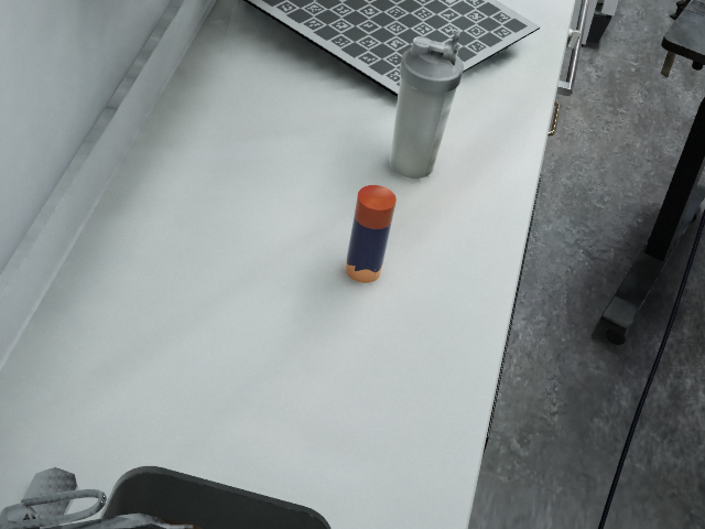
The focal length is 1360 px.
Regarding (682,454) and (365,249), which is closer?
(365,249)

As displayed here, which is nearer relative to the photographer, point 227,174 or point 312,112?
point 227,174

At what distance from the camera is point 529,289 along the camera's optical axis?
3.26 metres

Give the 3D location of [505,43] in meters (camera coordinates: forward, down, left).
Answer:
(2.334, -0.375, -0.259)

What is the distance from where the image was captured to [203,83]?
219.2cm

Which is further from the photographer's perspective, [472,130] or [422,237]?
[472,130]

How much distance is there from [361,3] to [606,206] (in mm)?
1417

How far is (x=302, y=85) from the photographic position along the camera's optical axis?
2.22 metres

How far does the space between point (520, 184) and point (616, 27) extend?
2.25 metres

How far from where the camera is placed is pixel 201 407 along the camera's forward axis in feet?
5.53

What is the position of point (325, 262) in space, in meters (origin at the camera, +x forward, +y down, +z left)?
(1.914, -0.002, 0.038)

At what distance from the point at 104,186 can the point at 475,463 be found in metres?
0.69

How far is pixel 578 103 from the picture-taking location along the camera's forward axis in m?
3.87

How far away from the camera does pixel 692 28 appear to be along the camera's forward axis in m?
2.69

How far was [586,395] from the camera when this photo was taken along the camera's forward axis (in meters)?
3.02

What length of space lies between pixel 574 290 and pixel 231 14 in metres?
1.28

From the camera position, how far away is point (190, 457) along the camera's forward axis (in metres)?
1.62
